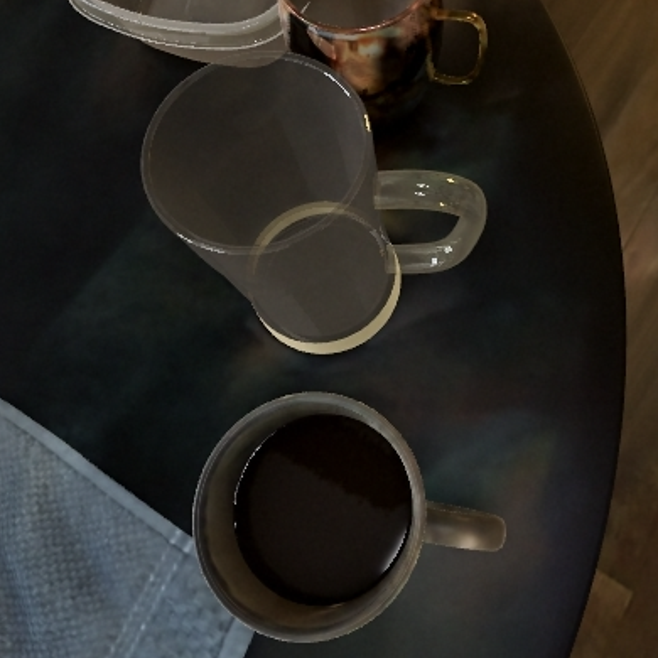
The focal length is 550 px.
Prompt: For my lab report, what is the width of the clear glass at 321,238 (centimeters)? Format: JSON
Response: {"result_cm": 7.9}

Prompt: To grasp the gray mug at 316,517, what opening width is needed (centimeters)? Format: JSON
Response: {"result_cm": 8.8}

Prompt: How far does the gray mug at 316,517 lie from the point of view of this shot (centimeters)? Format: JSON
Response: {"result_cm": 23.3}

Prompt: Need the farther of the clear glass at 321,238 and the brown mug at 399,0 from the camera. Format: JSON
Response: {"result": "brown mug"}

